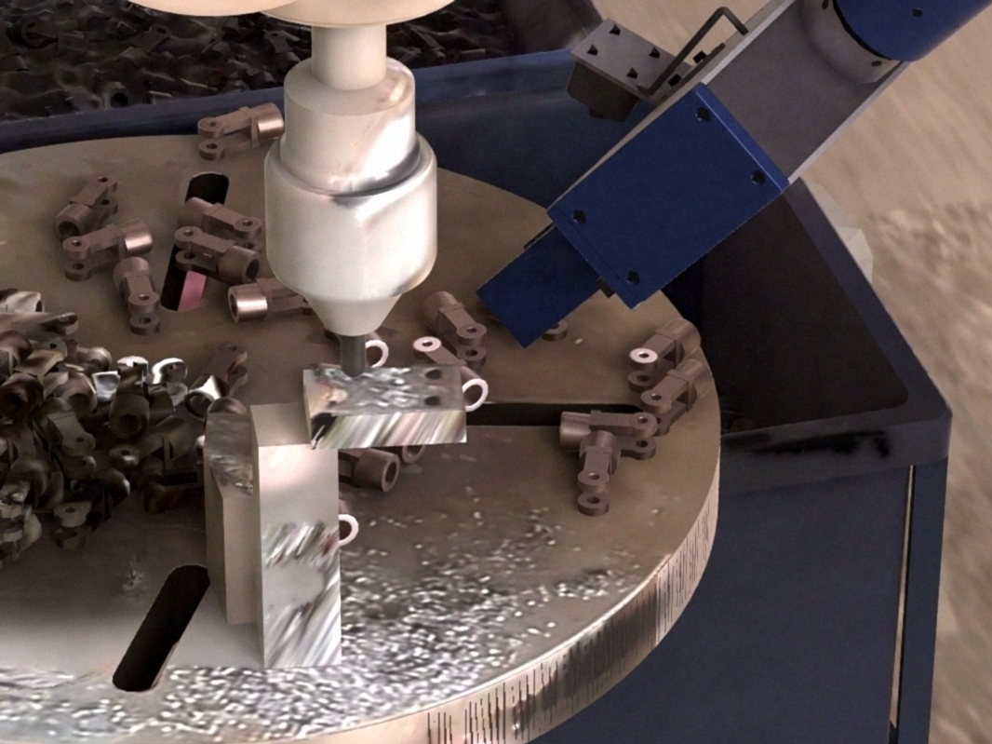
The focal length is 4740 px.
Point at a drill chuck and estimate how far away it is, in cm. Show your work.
Location: (318, 220)
Edges: (265, 189), (436, 189)
Size in pixels = 436 - 265 = 171 px
Real size ≈ 5.1 cm
Distance from the camera = focal length * real size / size in pixels = 4740 * 5.1 / 171 = 141.4 cm
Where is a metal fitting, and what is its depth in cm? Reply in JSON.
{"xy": [20, 502], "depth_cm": 155.1}
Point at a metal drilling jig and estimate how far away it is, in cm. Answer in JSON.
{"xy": [299, 610], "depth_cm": 150.9}
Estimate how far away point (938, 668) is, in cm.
296.5
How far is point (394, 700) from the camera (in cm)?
150.7
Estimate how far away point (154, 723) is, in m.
1.496
